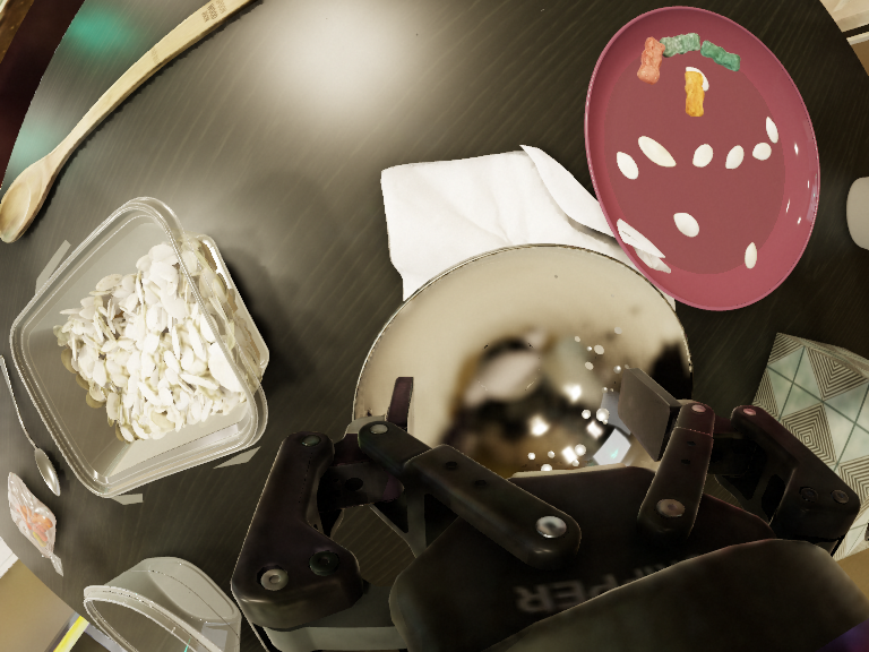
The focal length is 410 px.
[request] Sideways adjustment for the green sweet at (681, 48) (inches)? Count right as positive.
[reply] +4.4
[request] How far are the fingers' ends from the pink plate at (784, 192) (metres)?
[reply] 0.241
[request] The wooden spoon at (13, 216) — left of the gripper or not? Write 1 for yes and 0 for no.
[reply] 1
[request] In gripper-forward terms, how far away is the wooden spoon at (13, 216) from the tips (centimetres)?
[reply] 6.7
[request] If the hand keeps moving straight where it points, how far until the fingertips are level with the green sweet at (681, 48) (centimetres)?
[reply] 5.7
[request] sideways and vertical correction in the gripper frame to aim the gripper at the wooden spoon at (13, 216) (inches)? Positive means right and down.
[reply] (-15.2, -4.0)
